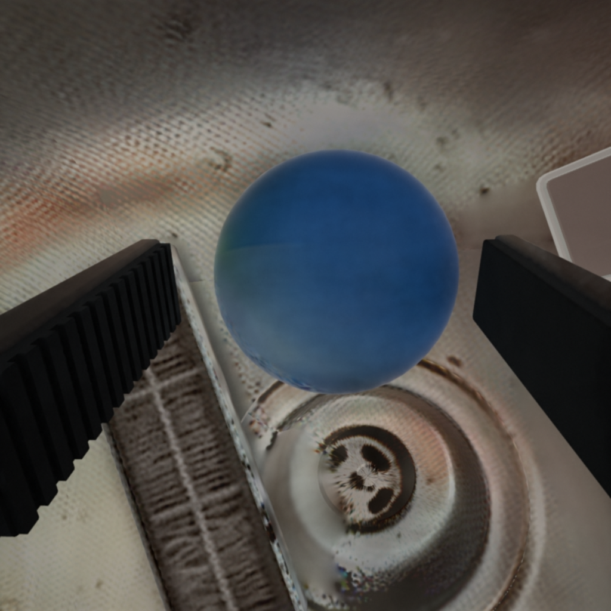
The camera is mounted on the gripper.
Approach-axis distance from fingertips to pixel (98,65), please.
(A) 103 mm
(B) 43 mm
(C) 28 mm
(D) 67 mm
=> (C) 28 mm
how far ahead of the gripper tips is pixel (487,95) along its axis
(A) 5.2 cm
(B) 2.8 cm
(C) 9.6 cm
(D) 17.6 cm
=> (A) 5.2 cm
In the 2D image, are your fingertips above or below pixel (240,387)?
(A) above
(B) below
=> (A) above
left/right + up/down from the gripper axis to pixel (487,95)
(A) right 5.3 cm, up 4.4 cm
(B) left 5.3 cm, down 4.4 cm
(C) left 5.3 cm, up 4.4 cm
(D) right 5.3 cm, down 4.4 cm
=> (A) right 5.3 cm, up 4.4 cm
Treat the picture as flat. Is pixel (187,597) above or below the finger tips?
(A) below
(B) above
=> (A) below
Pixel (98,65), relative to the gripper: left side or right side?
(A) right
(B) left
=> (B) left
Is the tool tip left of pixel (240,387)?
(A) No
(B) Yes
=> (A) No
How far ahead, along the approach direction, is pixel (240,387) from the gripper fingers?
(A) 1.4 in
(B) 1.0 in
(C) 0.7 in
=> (A) 1.4 in
